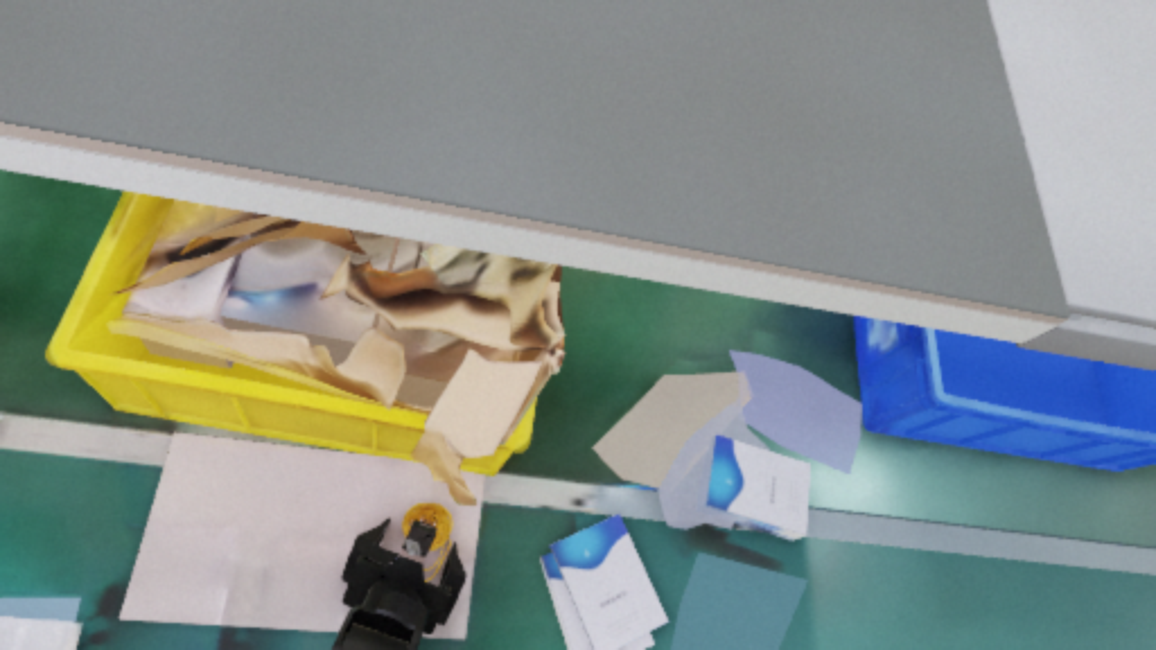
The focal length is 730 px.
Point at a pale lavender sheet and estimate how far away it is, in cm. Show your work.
Position in the image: (809, 402)
Edge pixels: (776, 443), (808, 370)
Span in the image = √((808 - 776)² + (443 - 370)²) = 80 px
Actual span ≈ 11.6 cm
Distance from the camera = focal length · actual span / span in the image = 730 · 11.6 / 80 = 105.8 cm
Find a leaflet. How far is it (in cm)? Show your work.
Position in the image: (633, 603)
Edge pixels: (583, 530), (633, 640)
Span in the image = √((633 - 583)² + (640 - 530)²) = 121 px
Actual span ≈ 13.9 cm
Distance from the camera = focal length · actual span / span in the image = 730 · 13.9 / 121 = 83.9 cm
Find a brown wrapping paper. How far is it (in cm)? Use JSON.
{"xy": [520, 292], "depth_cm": 71.4}
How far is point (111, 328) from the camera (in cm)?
74.6
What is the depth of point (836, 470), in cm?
104.2
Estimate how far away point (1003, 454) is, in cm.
112.7
